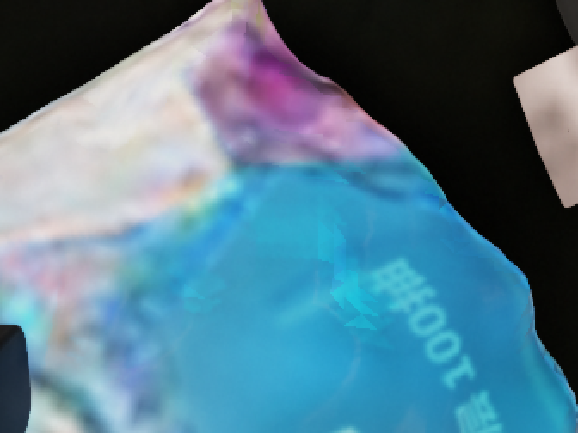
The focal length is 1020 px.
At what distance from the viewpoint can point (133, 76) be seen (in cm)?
16.7

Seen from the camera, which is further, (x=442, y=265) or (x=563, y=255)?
(x=563, y=255)

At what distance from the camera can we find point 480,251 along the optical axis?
15.6 centimetres

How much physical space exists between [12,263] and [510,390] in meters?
0.079

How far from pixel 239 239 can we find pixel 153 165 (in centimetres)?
1.9

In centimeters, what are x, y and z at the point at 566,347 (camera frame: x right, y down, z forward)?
(5.3, 2.5, 19.4)

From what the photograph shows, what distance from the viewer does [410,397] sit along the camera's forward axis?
149 mm

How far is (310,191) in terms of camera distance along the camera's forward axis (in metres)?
0.153

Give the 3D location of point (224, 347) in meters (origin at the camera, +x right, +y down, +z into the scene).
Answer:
(-0.009, 0.019, 0.146)

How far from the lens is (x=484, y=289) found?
0.152 meters

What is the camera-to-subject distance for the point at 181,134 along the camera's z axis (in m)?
0.158

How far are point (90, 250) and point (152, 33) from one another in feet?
0.156

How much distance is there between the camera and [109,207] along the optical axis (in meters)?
0.157

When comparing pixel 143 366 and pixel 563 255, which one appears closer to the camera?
pixel 143 366

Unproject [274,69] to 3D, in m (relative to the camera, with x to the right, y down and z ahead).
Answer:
(-0.002, -0.024, 0.164)

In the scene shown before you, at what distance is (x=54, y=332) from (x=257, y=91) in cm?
4.9

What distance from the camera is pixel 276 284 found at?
0.147 metres

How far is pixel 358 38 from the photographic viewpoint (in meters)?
0.184

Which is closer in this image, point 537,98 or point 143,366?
point 143,366

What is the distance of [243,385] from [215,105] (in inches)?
1.73
